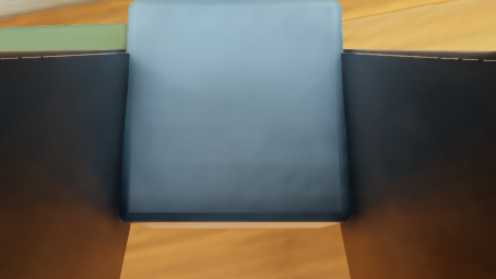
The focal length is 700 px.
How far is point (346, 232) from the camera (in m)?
0.092
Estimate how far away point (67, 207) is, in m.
0.065
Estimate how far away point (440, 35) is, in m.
0.198
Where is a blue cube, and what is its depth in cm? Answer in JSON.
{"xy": [262, 88], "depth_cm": 9.1}
